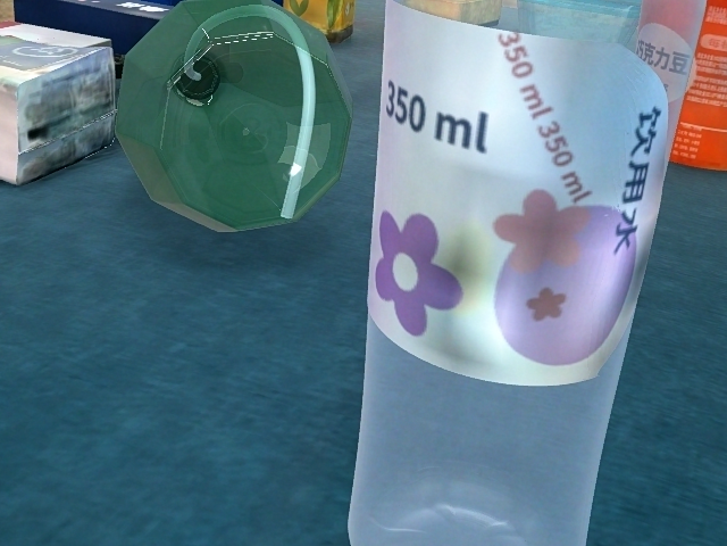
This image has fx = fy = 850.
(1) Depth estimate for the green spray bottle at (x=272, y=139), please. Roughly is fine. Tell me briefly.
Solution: 32 cm from the camera.
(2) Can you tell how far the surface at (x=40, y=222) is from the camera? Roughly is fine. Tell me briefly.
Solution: It's 36 cm away.
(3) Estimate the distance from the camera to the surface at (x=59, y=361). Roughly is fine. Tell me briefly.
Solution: Roughly 27 cm from the viewpoint.
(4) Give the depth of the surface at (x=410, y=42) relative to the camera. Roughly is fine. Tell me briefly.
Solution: I'd say 14 cm.
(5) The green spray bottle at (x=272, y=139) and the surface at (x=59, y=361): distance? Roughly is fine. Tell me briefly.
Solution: Just about 11 cm.
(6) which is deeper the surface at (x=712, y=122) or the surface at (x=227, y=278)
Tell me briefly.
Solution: Looks like the surface at (x=712, y=122).
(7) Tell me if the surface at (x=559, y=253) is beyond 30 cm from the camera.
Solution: No.
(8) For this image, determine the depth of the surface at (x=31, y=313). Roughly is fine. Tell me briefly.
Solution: The camera is 30 cm from the surface at (x=31, y=313).
